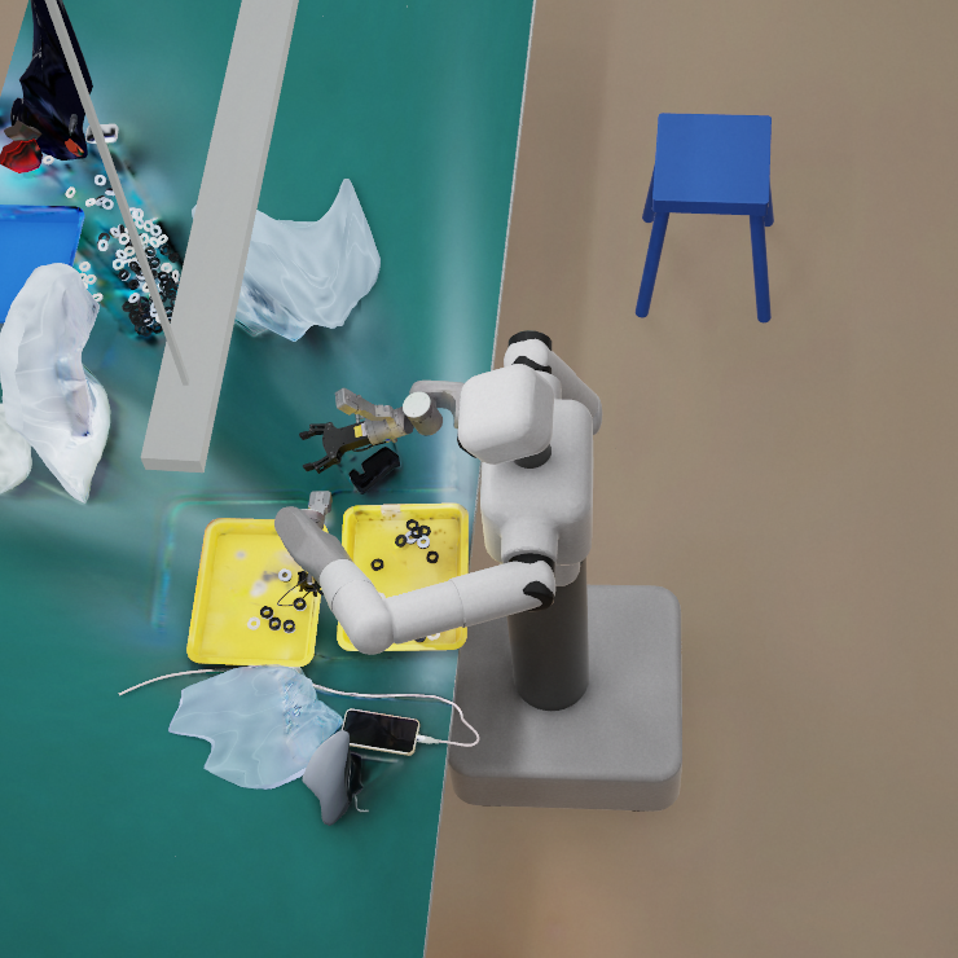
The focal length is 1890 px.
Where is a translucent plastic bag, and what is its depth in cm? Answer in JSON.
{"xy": [263, 730], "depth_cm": 371.9}
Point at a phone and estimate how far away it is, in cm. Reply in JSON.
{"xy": [374, 735], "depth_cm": 369.6}
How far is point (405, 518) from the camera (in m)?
3.940
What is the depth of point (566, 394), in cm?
364.7
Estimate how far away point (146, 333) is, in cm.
426.4
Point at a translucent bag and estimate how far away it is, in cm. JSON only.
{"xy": [338, 259], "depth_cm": 421.3}
